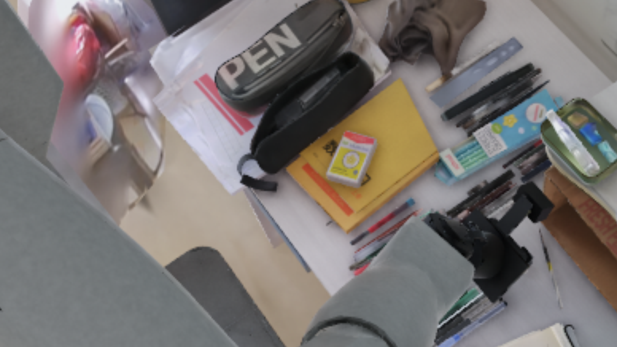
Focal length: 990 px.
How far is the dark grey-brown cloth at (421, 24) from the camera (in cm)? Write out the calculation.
Actual size: about 11.8 cm
Edge pixels: (386, 15), (464, 36)
Size in the image = sqrt((464 - 386)^2 + (36 - 15)^2) = 81 px
Distance from the camera = focal length * actual size / size in the image = 990 * 11.8 / 81 = 144.2 cm
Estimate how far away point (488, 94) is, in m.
1.425
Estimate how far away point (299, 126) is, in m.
1.383
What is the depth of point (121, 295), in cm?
62.3
